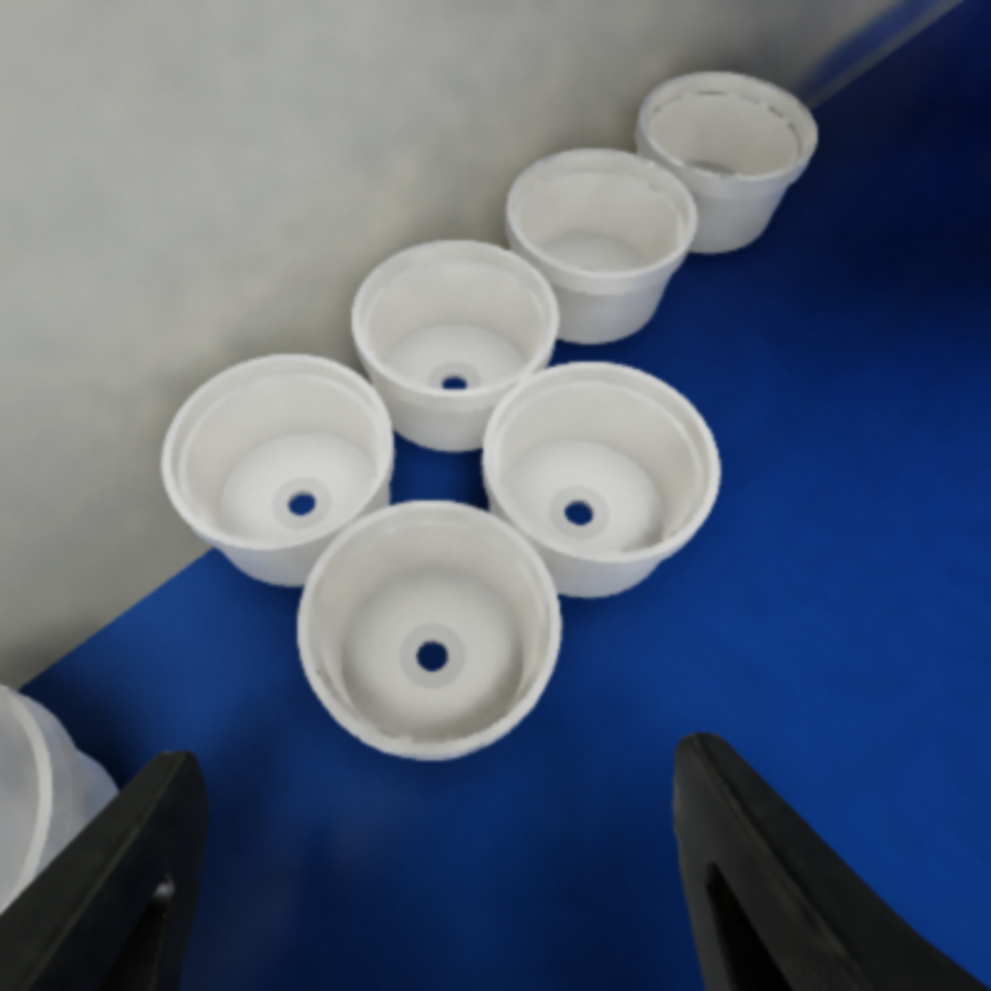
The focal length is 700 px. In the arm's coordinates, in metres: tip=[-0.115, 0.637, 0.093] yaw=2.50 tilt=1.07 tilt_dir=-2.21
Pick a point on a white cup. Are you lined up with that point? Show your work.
White cup: pixel (407, 563)
Spot straight below the gripper: (442, 800)
Gap right in the picture ≈ -0.007 m
Gap up in the picture ≈ 0.050 m
Picture right, in the arm's axes = (cos(yaw), sin(yaw)) = (cos(2.50), sin(2.50)) = (-0.801, 0.598)
Picture up, in the arm's axes = (-sin(yaw), cos(yaw)) = (-0.598, -0.801)
Move = gap right × picture right + gap up × picture up = -0.007 × (-0.801, 0.598) + 0.050 × (-0.598, -0.801) = (-0.024, -0.044) m
New position = tip + move = (-0.115, 0.637) + (-0.024, -0.044) = (-0.139, 0.593) m
Length of the move = √((-0.024)² + (-0.044)²) = 0.050 m
Lined up (within 0.02 m)? 0.050 ≥ 0.02, so no
